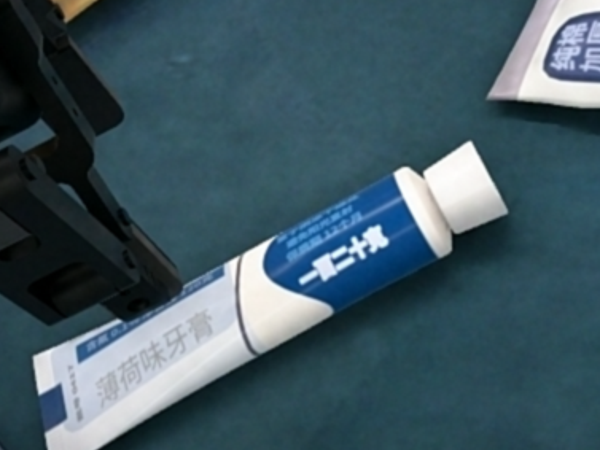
Tell me the distance from the camera to the toothpaste located at (153, 352).
(A) 16 in
(B) 36 in
(A) 16 in
Out of point (284, 155) and point (352, 280), which is closer in?
(A) point (352, 280)
(B) point (284, 155)
(A) point (352, 280)
Estimate the camera's range to point (492, 59).
(A) 18 in
(B) 10 in
(A) 18 in
Straight-line distance, the toothpaste located at (153, 352) to point (492, 59)?
(A) 7 in
(B) 4 in
(A) 7 in
i need the depth for point (18, 403)
(A) 8 in
(B) 4 in
(C) 2 in
(D) 18 in
(D) 18 in
What's the distance from my viewpoint to point (126, 372)?
(A) 33 in
(B) 66 in
(C) 8 in
(D) 17 in
(D) 17 in
